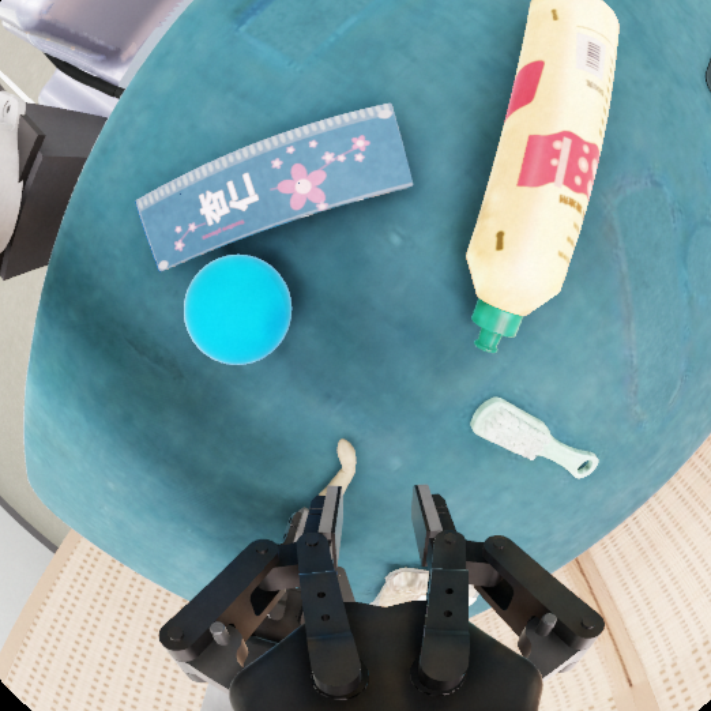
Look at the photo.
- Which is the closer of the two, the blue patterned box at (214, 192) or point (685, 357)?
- The blue patterned box at (214, 192).
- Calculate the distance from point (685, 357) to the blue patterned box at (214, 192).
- 0.423 meters.
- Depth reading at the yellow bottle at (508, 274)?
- 0.153 meters.
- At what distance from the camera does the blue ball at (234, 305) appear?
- 0.158 meters.
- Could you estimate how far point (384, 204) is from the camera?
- 0.191 meters.
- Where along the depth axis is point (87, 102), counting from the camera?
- 0.403 meters.
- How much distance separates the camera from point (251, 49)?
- 0.147 meters.
